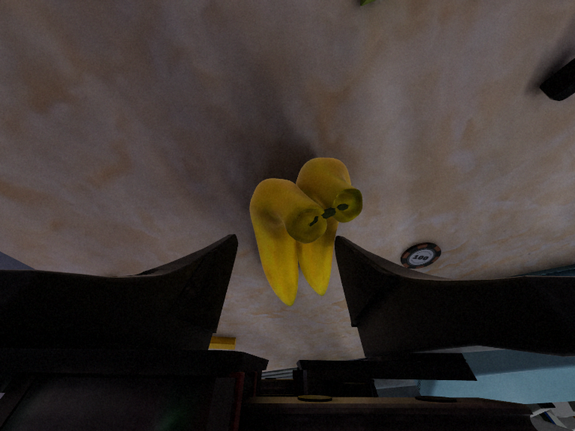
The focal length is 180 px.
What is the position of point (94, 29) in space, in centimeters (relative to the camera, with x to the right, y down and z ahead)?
(-10.5, -10.1, 9.6)

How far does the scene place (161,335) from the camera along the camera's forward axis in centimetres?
6.6

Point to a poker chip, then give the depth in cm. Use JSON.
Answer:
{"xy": [419, 254], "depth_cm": 19.3}

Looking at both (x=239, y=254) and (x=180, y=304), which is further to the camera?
(x=239, y=254)

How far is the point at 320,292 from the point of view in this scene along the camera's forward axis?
188mm

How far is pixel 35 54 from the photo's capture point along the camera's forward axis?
10.2 centimetres

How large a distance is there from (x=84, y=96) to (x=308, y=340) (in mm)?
423

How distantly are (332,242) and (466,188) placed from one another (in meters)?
0.12

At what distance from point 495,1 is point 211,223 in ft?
0.76

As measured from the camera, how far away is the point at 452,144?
0.428ft

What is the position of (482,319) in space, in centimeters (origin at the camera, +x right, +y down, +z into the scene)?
(4.5, 2.4, 4.1)

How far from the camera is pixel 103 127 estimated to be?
12.4cm

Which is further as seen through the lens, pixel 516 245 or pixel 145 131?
pixel 516 245

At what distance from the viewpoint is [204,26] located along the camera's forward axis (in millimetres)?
95

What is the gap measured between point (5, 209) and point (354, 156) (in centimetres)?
31.6

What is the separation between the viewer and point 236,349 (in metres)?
0.36

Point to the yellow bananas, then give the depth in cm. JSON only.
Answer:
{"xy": [311, 210], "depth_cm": 5.9}

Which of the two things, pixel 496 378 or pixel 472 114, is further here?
pixel 496 378

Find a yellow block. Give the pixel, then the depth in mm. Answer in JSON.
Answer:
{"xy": [223, 345], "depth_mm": 319}

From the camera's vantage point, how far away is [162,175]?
0.14 m
